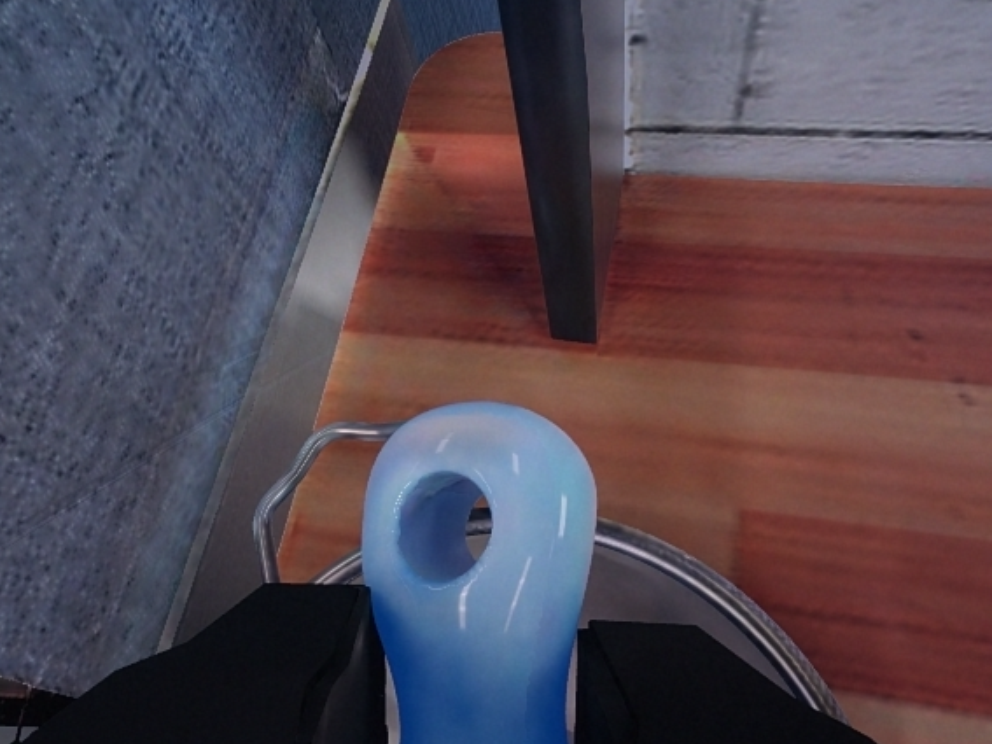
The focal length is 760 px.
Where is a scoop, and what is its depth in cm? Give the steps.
Pixel: (504, 617)
Opposite edges: (372, 610), (580, 610)
Size in the image = 580 - 372 = 208 px
Real size ~ 1.8 cm
Distance from the camera = focal length * real size / size in the image = 760 * 1.8 / 208 = 6.6 cm
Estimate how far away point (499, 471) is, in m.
0.065
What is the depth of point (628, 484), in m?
0.147
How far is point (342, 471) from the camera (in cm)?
15.8
